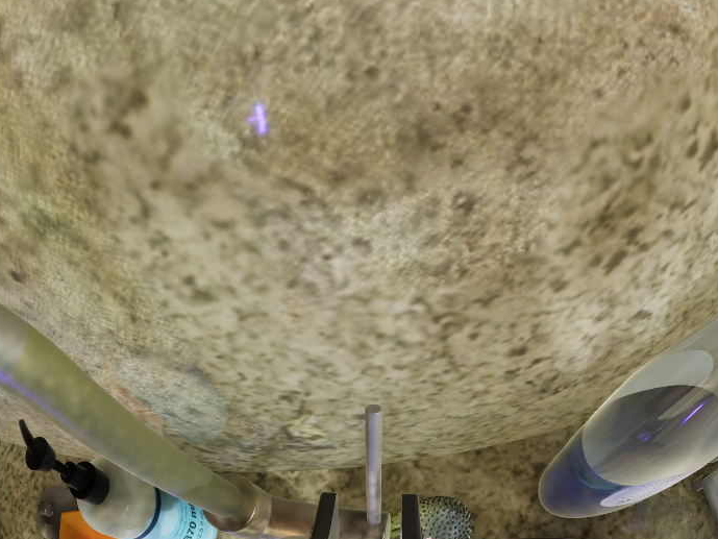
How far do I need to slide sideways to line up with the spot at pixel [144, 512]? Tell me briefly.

Estimate: 147 mm left.

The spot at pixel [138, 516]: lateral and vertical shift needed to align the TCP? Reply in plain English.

149 mm left and 56 mm down to line up with the spot at pixel [138, 516].

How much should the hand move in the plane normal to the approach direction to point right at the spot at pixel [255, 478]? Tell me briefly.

Move 110 mm left and 92 mm down.

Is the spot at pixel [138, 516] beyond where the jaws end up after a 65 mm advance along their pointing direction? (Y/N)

N.

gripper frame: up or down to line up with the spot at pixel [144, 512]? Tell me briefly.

Move the gripper down.

